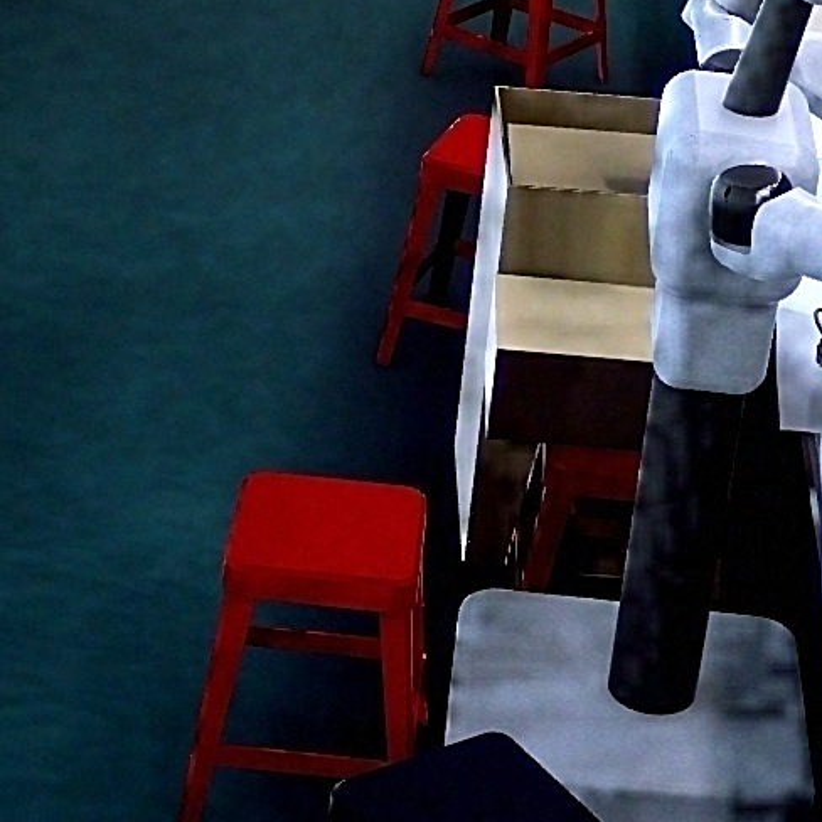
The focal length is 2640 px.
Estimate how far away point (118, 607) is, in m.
4.37
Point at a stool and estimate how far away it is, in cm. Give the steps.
Position in the image: (307, 534)
Edges: (301, 774), (353, 480)
Span in the image = √((353 − 301)² + (774 − 480)²) = 299 px
Real span ≈ 43.7 cm
Distance = focal length × real span / span in the image = 2640 × 43.7 / 299 = 385.8 cm
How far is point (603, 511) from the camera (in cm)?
455.9
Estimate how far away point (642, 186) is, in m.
4.32
